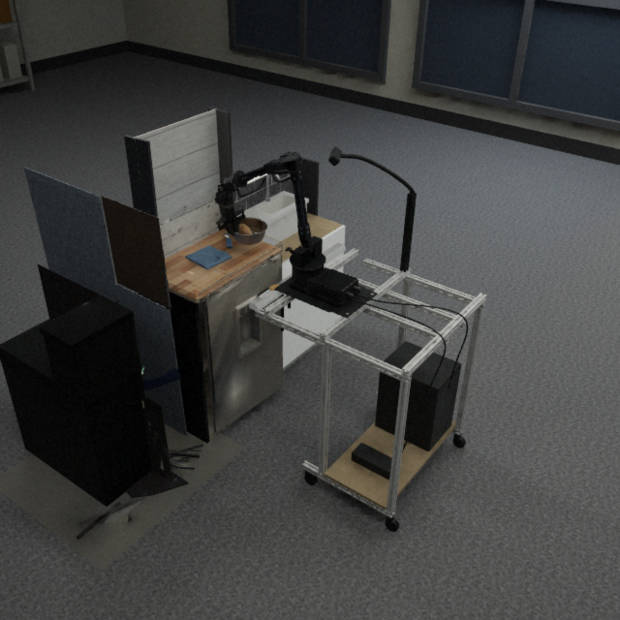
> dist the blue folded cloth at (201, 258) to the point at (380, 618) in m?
Roughly 1.17 m
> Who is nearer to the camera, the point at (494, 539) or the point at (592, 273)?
The point at (494, 539)
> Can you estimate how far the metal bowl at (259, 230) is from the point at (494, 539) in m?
Roughly 1.19 m
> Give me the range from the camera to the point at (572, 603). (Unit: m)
Roughly 1.91 m
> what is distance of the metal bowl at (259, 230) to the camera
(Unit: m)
Roughly 2.30 m
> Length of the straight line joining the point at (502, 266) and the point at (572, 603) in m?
Roughly 1.85 m
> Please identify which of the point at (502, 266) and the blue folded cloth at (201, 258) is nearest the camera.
The blue folded cloth at (201, 258)
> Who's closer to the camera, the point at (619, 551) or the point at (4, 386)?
The point at (619, 551)
